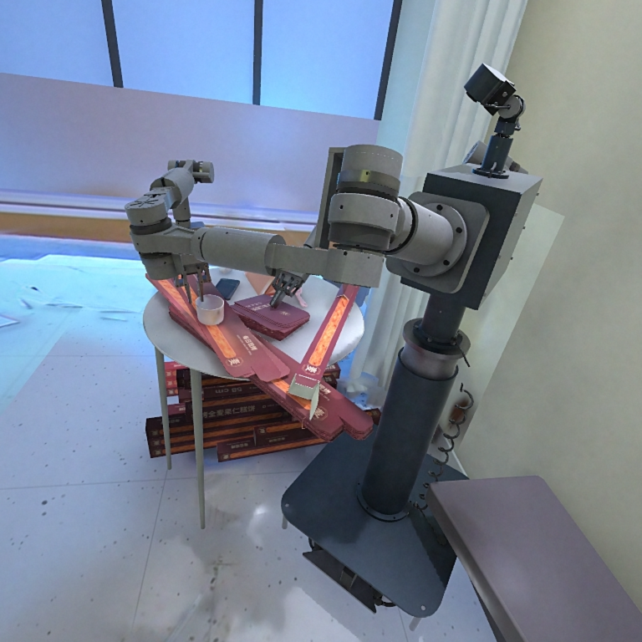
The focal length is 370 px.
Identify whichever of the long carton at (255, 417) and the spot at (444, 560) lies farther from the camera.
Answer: the long carton at (255, 417)
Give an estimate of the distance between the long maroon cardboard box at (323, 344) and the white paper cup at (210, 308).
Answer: approximately 37.9 centimetres
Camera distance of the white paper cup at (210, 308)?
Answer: approximately 110.2 centimetres
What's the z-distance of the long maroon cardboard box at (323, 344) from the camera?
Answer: approximately 94.8 centimetres
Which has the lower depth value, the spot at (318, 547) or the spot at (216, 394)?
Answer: the spot at (318, 547)
